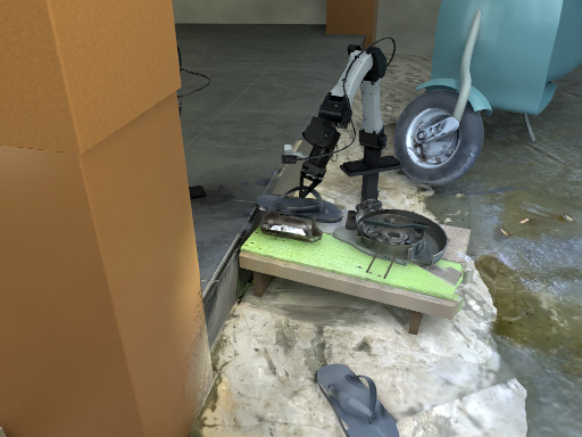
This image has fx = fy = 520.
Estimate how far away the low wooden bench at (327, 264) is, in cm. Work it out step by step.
Physical span ~ 56.8 cm
Edges: (241, 251), (459, 284)
Span in pixels = sqrt((459 - 241)**2 + (284 - 251)**2) = 220 px
Depth = focal length * physical span / span in pixels = 520 * 56.8 / 220 = 134.3 cm
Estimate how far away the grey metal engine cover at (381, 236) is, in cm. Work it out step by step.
Physical span ~ 26.7 cm
Edges: (347, 217), (432, 265)
Span in pixels = sqrt((432 - 347)**2 + (265 - 217)**2) = 98 px
Depth = focal length * physical span / span in pixels = 520 * 26.7 / 98 = 141.7 cm
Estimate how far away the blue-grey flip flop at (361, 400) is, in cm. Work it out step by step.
Physical span ~ 9.9 cm
Edges: (336, 415), (377, 392)
Span in pixels = sqrt((377 - 336)**2 + (415 - 392)**2) = 47 px
Depth = focal length * physical span / span in pixels = 520 * 9.9 / 47 = 109.5 cm
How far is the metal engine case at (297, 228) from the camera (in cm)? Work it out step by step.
Physical span ~ 18.3 cm
Edges: (260, 222), (322, 233)
Span in pixels = sqrt((322 - 260)**2 + (233 - 222)**2) = 63 px
Depth = focal length * physical span / span in pixels = 520 * 18.3 / 63 = 151.0 cm
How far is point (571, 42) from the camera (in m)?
2.38
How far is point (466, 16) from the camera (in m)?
2.02
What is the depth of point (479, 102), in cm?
182.7
